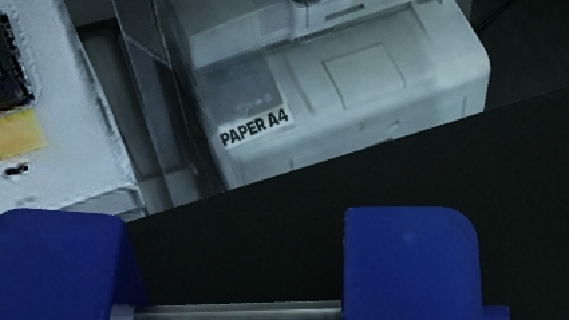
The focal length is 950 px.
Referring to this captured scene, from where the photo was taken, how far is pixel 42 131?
3.454 feet

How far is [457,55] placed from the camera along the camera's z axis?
1314 mm

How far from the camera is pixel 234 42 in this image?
4.145 feet

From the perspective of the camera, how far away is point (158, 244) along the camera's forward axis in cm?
27.9

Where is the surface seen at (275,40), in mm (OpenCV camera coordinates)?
(-10, -160, 1311)

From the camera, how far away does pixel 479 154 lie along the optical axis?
0.289 m

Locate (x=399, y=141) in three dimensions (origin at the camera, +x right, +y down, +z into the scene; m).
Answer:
(0.036, -0.006, 0.294)

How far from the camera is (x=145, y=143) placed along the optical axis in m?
1.511

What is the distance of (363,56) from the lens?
1.316 metres

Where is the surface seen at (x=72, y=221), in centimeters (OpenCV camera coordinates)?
(-4.0, 1.2, 18.8)

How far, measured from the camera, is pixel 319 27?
1.275 metres

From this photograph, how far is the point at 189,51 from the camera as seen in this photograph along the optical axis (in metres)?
1.244
